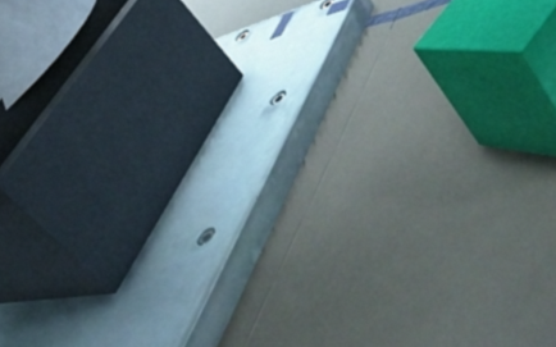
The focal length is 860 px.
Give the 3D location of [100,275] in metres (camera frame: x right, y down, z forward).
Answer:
(-0.075, 0.043, 0.369)

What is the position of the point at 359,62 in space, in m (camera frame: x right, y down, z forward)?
(0.040, -0.055, 0.424)

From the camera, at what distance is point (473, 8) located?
0.952ft

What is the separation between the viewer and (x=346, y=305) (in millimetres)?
306

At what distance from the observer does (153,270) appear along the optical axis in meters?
0.37

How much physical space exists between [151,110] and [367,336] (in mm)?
167

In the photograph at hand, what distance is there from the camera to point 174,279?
356mm

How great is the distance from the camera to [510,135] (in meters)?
0.30

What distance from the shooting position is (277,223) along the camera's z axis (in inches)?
14.50

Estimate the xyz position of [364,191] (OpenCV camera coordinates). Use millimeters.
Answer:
(35, 7, 346)

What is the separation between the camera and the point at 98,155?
377 millimetres

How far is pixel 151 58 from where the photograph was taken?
16.04 inches

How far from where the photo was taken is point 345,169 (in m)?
0.37
